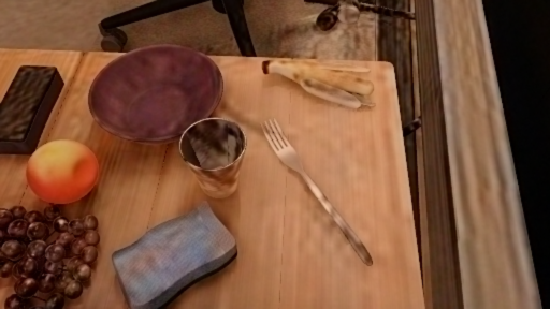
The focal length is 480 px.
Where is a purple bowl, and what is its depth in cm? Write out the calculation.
Pixel: (138, 109)
Endpoints: (88, 94), (222, 94)
Apparent span = 222 − 88 = 134 px
Physical span ≈ 16.5 cm
Depth = focal length × physical span ÷ apparent span = 480 × 16.5 ÷ 134 = 59.1 cm
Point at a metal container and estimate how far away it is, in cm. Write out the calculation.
Pixel: (218, 140)
Endpoints: (198, 121), (238, 184)
Apparent span = √((238 − 198)² + (184 − 121)²) = 75 px
Physical span ≈ 8.4 cm
Depth = focal length × physical span ÷ apparent span = 480 × 8.4 ÷ 75 = 53.8 cm
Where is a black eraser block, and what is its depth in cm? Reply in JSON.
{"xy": [19, 117], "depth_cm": 58.0}
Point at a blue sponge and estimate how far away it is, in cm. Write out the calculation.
Pixel: (176, 268)
Endpoints: (121, 291), (224, 226)
Apparent span = √((224 − 121)² + (291 − 226)²) = 122 px
Physical span ≈ 11.6 cm
Depth = focal length × physical span ÷ apparent span = 480 × 11.6 ÷ 122 = 45.6 cm
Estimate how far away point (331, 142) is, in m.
0.596
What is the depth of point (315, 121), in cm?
61.6
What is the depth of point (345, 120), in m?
0.617
